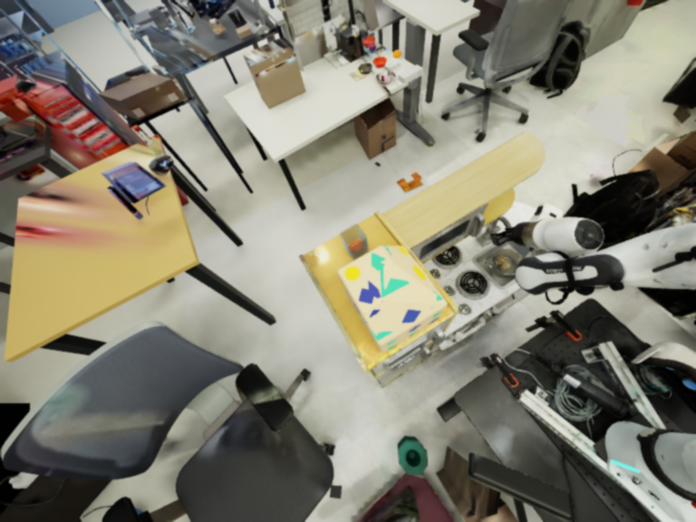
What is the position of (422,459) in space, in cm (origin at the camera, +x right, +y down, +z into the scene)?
(32.9, 87.6, 123.5)

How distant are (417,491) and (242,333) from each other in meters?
1.299

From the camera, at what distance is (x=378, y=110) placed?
2.452m

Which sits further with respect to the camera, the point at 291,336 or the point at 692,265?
the point at 291,336

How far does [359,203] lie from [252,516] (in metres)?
1.847

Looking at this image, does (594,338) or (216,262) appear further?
(216,262)

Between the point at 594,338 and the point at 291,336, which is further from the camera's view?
the point at 291,336

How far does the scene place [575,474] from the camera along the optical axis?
773 millimetres

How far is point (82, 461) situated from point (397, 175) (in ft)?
7.398

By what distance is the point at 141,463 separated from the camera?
1.023 metres

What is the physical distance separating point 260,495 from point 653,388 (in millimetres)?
1303

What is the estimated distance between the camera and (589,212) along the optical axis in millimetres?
1545

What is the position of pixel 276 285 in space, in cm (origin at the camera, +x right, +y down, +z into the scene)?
(-49.8, 16.8, 196.2)

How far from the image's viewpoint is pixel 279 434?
3.627 feet

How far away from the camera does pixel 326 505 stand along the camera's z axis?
1380 millimetres

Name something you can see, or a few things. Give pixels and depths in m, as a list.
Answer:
- open cardboard box (265, 69): 1.711 m
- microwave door (440, 243): 0.971 m
- silver aluminium extrusion (562, 430): 0.779 m
- desk chair (517, 39): 1.710 m

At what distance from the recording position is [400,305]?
58.6 centimetres

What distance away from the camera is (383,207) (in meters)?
2.131
